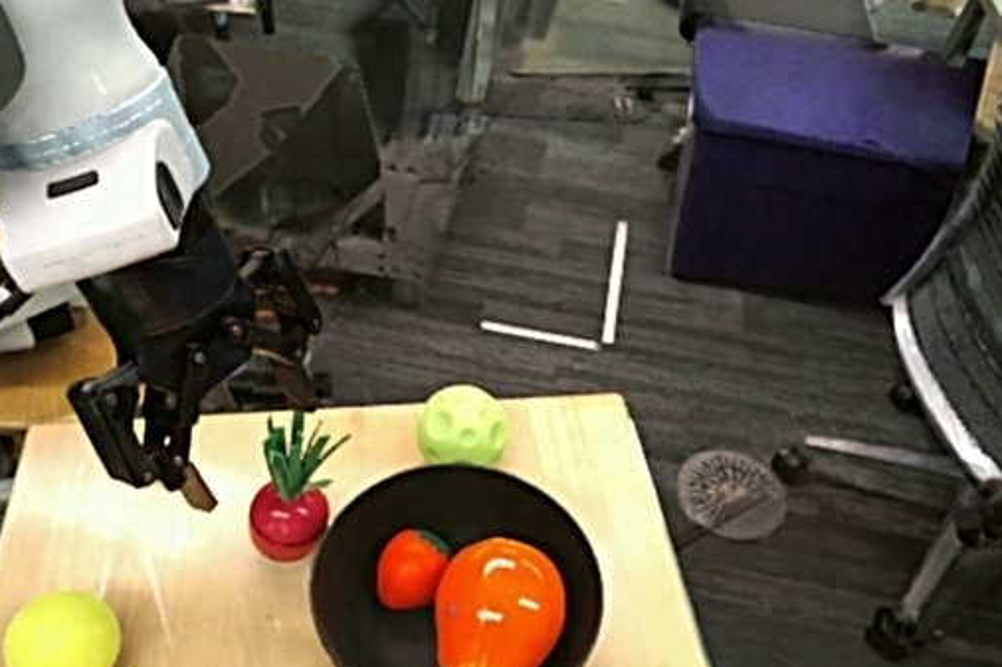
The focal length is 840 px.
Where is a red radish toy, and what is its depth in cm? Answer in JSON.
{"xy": [301, 515], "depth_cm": 52.1}
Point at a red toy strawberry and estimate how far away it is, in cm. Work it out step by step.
Position in the image: (406, 571)
Opposite edges: (393, 609), (428, 532)
Size in pixels = sqrt((428 - 393)**2 + (609 - 532)**2) = 85 px
Physical size ~ 5.2 cm
Distance = focal length * physical size / size in pixels = 840 * 5.2 / 85 = 51.4 cm
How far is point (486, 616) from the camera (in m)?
0.466
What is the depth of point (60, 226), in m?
0.324
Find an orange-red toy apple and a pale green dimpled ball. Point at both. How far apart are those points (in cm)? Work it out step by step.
Orange-red toy apple: pixel (523, 616), depth ~ 46.8 cm
Pale green dimpled ball: pixel (468, 424), depth ~ 56.8 cm
Difference across the image ~ 11.2 cm
Depth difference = 56.8 - 46.8 = 10.0 cm
Total distance = sqrt(difference across the image**2 + depth difference**2) = sqrt(11.2**2 + 10.0**2) = 15.0 cm
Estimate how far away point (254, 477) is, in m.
0.601
